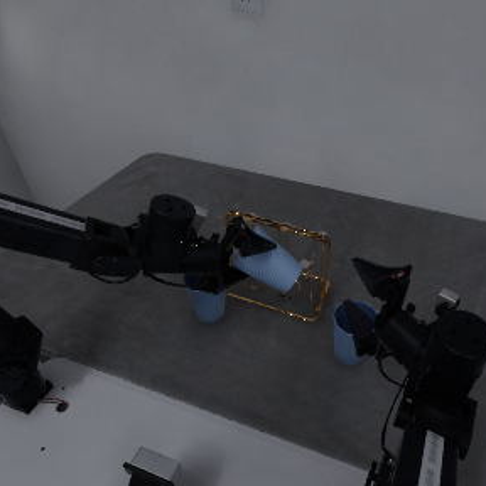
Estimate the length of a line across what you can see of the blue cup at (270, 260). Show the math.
Physical span ≈ 6.8 cm
Endpoints: (258, 279), (280, 246)
Span in pixels = sqrt((280 - 258)^2 + (279 - 246)^2) = 40 px
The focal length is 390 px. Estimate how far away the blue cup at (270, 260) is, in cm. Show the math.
Depth = focal length * physical span / span in pixels = 390 * 6.8 / 40 = 66.3 cm
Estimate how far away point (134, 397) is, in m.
0.677
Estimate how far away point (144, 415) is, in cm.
65.2
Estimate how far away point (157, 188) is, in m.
1.197
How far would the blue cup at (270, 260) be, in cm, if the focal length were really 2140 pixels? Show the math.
Depth = focal length * physical span / span in pixels = 2140 * 6.8 / 40 = 363.8 cm
